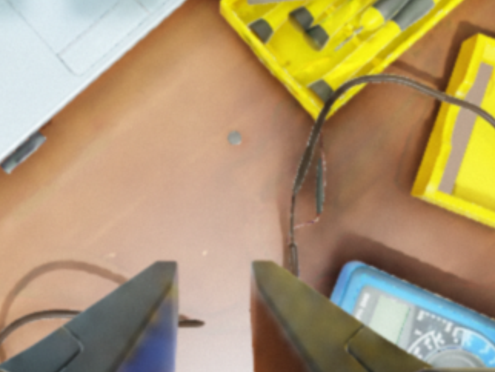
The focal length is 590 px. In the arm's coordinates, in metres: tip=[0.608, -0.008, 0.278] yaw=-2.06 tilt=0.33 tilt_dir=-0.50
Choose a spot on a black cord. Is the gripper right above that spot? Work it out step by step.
Black cord: at (303, 168)
Where the gripper would land: (213, 226)
Gap right in the image: about 0.040 m
Gap up in the image: about 0.028 m
Image right, in the arm's axes = (cos(yaw), sin(yaw)) = (cos(-2.06), sin(-2.06)) = (-0.470, -0.883)
Image up, in the arm's axes = (-sin(yaw), cos(yaw)) = (0.883, -0.470)
Move = gap right * image right + gap up * image up = 0.040 * (-0.470, -0.883) + 0.028 * (0.883, -0.470) = (0.006, -0.048) m
Goal = tip + move = (0.608, -0.008) + (0.006, -0.048) = (0.614, -0.056) m
Length of the move = sqrt(0.006^2 + (-0.048)^2) = 0.048 m
Lined up (within 0.02 m)? 0.048 >= 0.02, so no
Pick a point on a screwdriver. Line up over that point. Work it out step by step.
Screwdriver: at (352, 6)
Where the gripper would land: (213, 226)
Gap right in the image: about 0.068 m
Gap up in the image: about 0.108 m
Image right, in the arm's axes = (cos(yaw), sin(yaw)) = (cos(-2.06), sin(-2.06)) = (-0.470, -0.883)
Image up, in the arm's axes = (-sin(yaw), cos(yaw)) = (0.883, -0.470)
Move = gap right * image right + gap up * image up = 0.068 * (-0.470, -0.883) + 0.108 * (0.883, -0.470) = (0.063, -0.111) m
Goal = tip + move = (0.608, -0.008) + (0.063, -0.111) = (0.671, -0.119) m
Length of the move = sqrt(0.063^2 + (-0.111)^2) = 0.128 m
Lined up before moving (within 0.02 m)? 0.128 >= 0.02, so no
